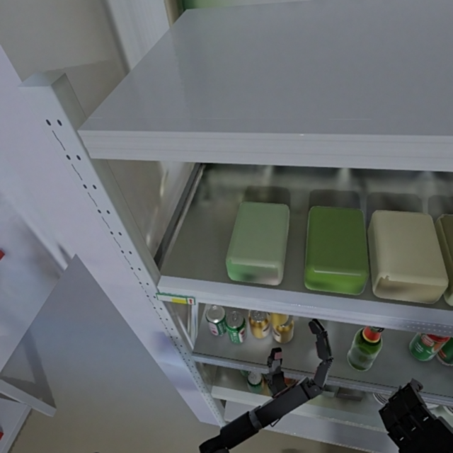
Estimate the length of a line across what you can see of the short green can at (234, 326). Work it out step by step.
Physical size: about 6.4 cm
Edges: (225, 328), (246, 325)
Size in the image = sqrt((246 - 225)^2 + (328 - 325)^2) = 21 px
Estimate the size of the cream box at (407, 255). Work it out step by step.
Physical size: about 19.7 cm
Edges: (404, 211), (411, 301)
Size in the image = sqrt((411 - 404)^2 + (301 - 211)^2) = 90 px
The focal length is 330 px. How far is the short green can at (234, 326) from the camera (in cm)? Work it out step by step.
Depth = focal length * physical size / size in the image = 330 * 6.4 / 21 = 100.6 cm
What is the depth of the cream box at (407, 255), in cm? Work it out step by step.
Depth = focal length * physical size / size in the image = 330 * 19.7 / 90 = 72.2 cm
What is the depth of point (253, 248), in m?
0.71
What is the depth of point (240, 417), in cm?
80.9
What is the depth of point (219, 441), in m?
0.80
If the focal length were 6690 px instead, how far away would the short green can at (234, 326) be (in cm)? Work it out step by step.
Depth = focal length * physical size / size in the image = 6690 * 6.4 / 21 = 2038.9 cm
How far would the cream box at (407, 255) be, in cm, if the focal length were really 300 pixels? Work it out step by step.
Depth = focal length * physical size / size in the image = 300 * 19.7 / 90 = 65.7 cm
